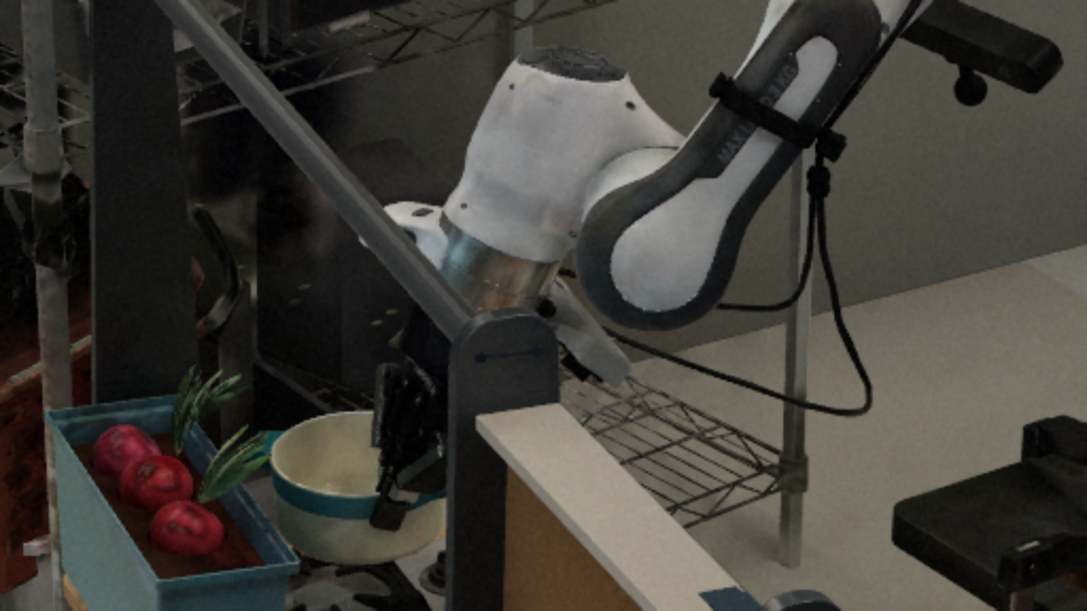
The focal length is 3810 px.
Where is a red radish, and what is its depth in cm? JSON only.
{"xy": [158, 486], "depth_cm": 258.3}
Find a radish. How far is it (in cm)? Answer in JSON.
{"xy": [166, 533], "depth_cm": 253.1}
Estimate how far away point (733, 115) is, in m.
2.391
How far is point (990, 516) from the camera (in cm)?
262.1
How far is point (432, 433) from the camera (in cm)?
254.9
